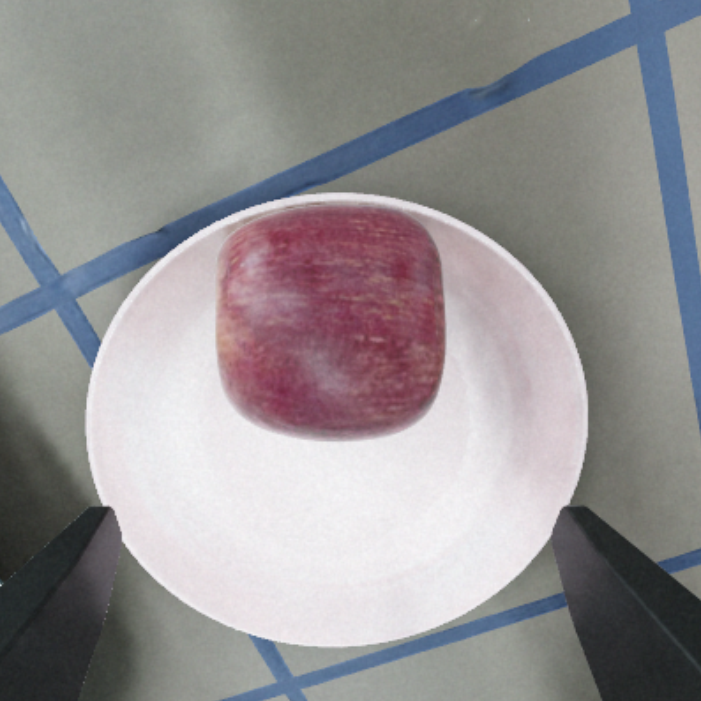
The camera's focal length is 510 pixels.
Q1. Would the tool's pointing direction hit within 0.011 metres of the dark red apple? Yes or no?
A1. no

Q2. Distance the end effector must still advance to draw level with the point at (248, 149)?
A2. Around 0.142 metres to go.

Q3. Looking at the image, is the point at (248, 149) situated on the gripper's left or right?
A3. Left!

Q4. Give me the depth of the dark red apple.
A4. It's roughly 0.131 metres from the lens.

